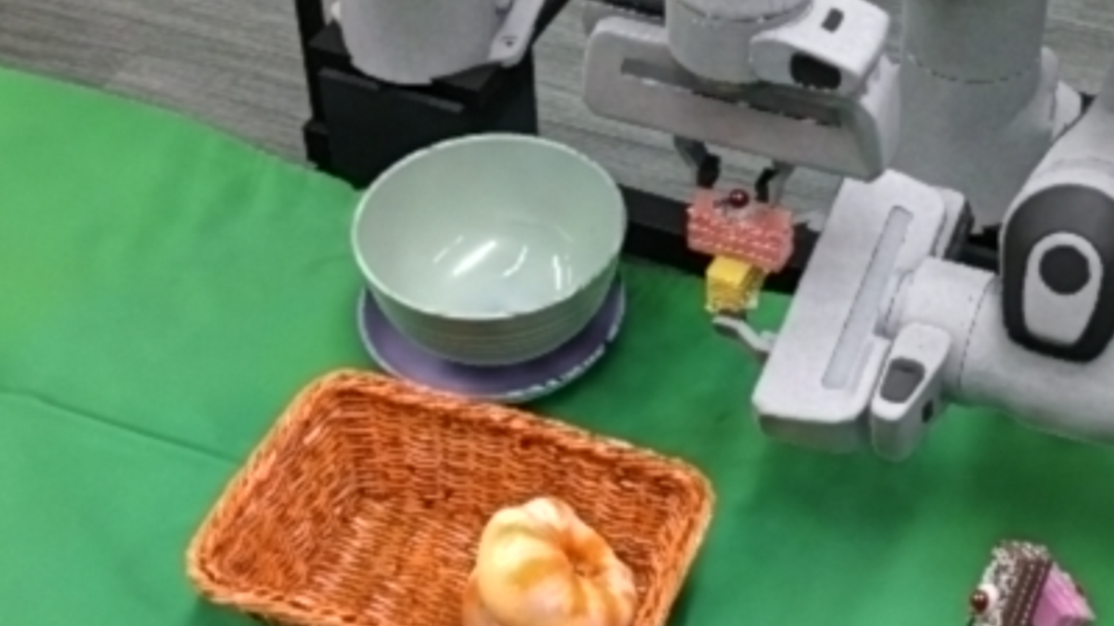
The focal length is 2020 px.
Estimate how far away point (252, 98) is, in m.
2.89
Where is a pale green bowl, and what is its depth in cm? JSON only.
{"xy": [491, 237], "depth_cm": 157.3}
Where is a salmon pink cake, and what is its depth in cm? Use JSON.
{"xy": [753, 226], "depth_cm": 129.9}
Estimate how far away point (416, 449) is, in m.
1.38
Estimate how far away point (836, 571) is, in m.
1.36
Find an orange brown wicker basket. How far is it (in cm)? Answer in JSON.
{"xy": [396, 482], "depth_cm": 138.6}
